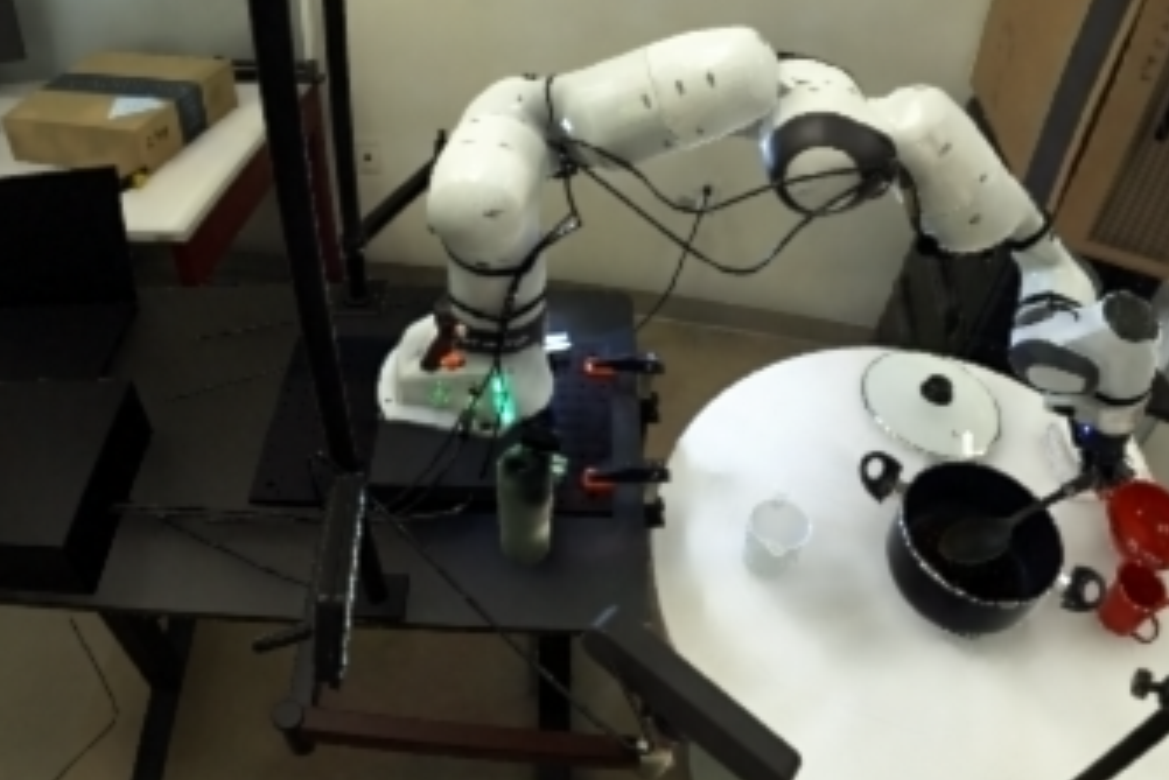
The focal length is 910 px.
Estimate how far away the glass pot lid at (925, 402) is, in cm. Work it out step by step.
Physical span ≈ 24.5 cm
Edges: (864, 372), (996, 438)
Apparent span = √((996 − 864)² + (438 − 372)²) = 148 px
Depth = focal length × physical span / apparent span = 910 × 24.5 / 148 = 150.6 cm
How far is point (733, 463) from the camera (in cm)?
133.2
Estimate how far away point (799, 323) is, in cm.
260.5
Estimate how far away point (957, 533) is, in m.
1.192
